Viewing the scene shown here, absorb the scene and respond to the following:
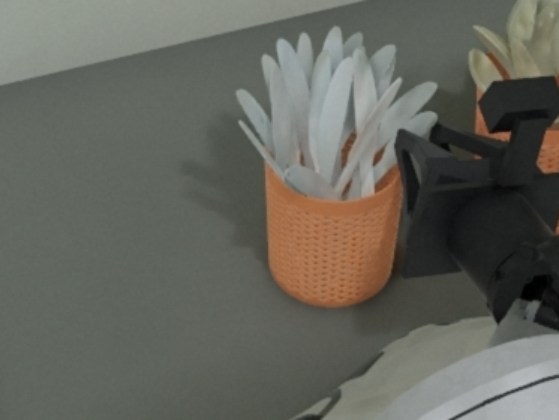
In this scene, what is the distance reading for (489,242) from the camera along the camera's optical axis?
5.948 feet

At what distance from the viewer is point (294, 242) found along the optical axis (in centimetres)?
195.5

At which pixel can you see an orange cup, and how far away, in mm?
(346, 291), 1982 mm

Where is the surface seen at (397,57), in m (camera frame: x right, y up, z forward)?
(0.084, 0.108, 2.158)

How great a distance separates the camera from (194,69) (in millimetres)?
2146

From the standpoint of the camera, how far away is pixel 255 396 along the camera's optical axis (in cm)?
194.2

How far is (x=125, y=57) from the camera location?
215.2cm

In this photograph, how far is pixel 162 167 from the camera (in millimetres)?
2080

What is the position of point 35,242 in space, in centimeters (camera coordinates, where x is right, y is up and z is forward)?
(-16.4, -2.2, 202.9)

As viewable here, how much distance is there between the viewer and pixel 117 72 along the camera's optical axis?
2.142 m

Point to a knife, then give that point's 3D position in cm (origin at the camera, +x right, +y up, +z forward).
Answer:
(339, 89), at (3.8, 7.7, 194.7)

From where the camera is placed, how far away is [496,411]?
0.993 m
